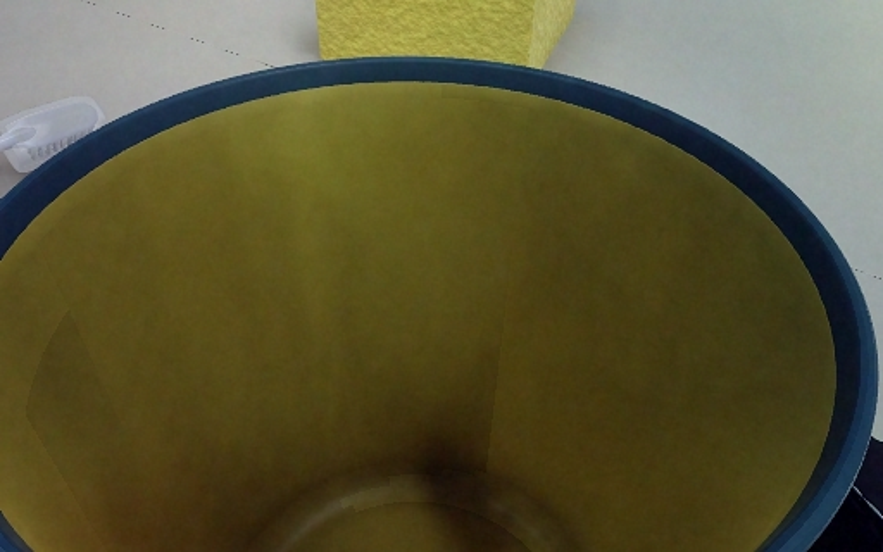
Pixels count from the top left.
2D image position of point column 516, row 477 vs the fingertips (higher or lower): lower
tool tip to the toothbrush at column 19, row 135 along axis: 15 cm
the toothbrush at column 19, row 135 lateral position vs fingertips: left: 14 cm
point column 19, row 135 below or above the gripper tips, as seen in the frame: above
